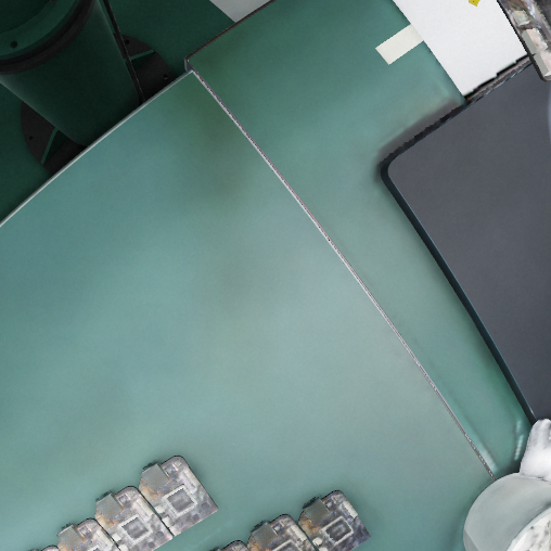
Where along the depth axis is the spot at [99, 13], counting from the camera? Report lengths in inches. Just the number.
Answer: 18.9
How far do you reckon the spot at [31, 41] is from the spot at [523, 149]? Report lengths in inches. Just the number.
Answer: 14.7
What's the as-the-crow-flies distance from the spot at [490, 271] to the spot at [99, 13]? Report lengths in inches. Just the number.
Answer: 16.2
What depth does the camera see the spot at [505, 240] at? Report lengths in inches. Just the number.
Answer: 14.6
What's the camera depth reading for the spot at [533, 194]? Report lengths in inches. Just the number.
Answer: 14.6
